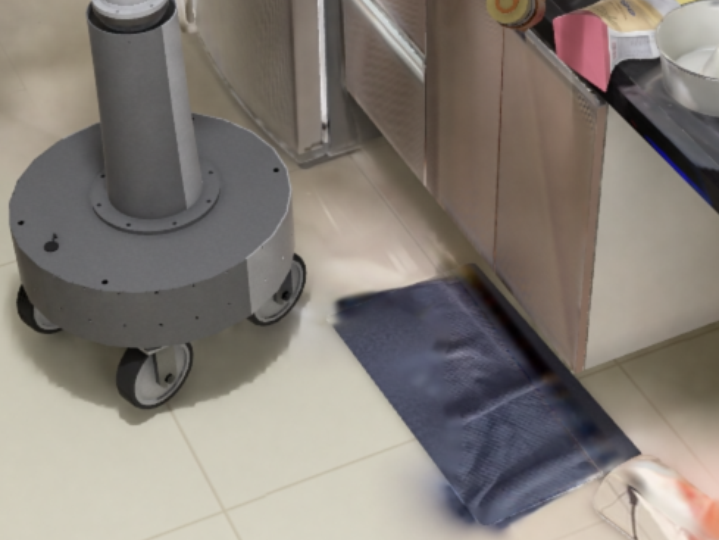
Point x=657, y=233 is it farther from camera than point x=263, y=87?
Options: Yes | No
No
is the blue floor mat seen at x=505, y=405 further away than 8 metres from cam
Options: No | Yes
No
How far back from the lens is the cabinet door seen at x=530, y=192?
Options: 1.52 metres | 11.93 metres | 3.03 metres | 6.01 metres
3.03 metres
